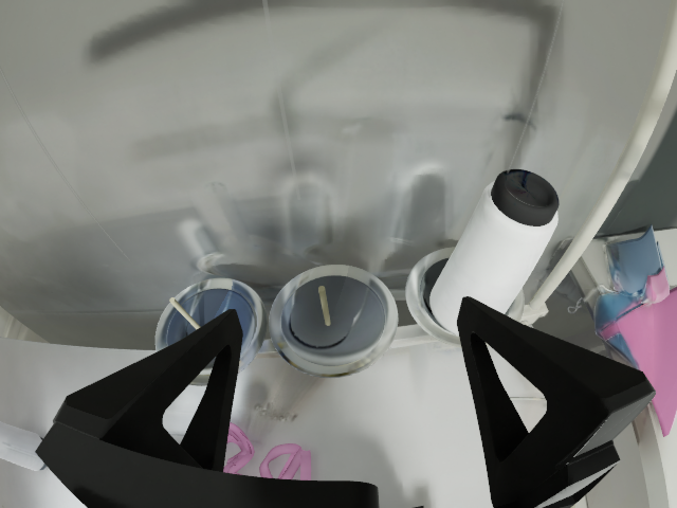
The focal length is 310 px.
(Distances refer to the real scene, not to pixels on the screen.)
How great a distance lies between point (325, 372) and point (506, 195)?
218mm

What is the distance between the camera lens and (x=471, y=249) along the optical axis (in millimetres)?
204

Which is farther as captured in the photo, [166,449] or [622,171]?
[622,171]

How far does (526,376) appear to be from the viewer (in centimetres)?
6.6

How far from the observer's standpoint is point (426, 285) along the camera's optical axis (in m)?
0.336

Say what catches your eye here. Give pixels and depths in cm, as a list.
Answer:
- large white thread cone (512,241): 16.8 cm
- fabric scraps (629,253): 37.4 cm

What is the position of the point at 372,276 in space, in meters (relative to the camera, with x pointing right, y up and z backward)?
(0.039, -0.026, -0.343)

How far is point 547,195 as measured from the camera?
0.159 metres

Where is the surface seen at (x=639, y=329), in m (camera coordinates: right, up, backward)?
(0.475, -0.119, -0.307)

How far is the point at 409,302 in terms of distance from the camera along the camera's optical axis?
0.324 metres

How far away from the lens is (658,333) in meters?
0.295

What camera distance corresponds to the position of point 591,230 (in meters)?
0.198

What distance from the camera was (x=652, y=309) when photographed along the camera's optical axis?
32.1cm

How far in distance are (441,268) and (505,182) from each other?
0.630 ft

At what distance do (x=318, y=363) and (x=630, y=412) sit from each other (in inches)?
10.60

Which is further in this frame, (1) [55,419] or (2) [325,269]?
(2) [325,269]

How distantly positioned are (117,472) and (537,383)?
93mm

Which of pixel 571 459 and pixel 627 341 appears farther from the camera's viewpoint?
pixel 627 341
